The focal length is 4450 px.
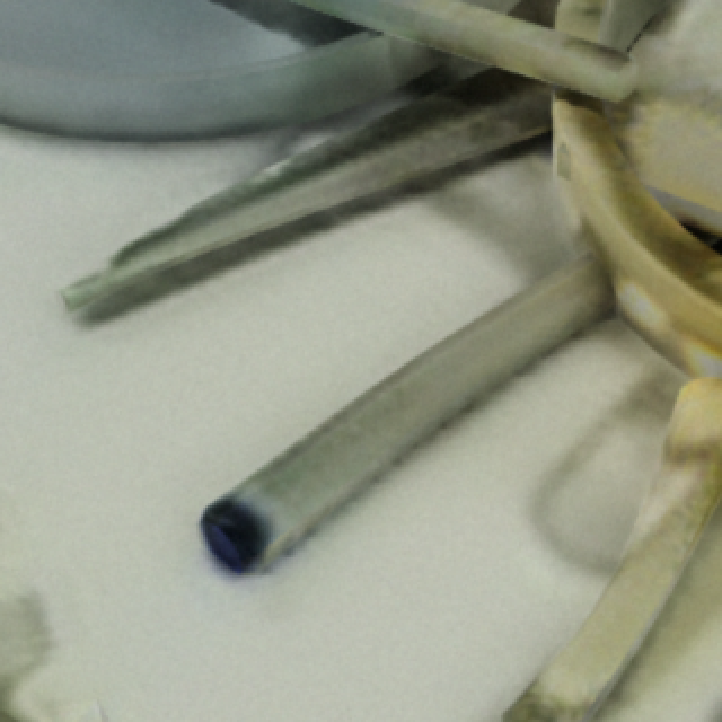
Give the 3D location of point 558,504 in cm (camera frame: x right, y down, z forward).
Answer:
(2.1, 1.5, 46.9)

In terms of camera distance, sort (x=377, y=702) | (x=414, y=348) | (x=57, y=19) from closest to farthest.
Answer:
1. (x=377, y=702)
2. (x=414, y=348)
3. (x=57, y=19)

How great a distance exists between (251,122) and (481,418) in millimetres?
49

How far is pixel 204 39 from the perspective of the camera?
513mm

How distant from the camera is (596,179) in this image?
18.83 inches

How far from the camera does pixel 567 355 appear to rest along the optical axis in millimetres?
483

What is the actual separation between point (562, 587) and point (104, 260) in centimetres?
6.5

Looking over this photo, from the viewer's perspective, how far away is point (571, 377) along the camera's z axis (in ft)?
1.58

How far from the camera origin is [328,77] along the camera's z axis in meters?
0.50

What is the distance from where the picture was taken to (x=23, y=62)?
0.51m

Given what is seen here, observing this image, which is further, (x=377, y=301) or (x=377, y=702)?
(x=377, y=301)

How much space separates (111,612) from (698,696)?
0.202ft

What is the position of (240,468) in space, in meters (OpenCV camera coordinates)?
(-0.013, 0.011, 0.474)

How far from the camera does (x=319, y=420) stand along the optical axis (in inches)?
18.82

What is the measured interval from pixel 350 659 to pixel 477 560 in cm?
1.8

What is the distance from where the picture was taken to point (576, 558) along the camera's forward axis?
1.524 feet
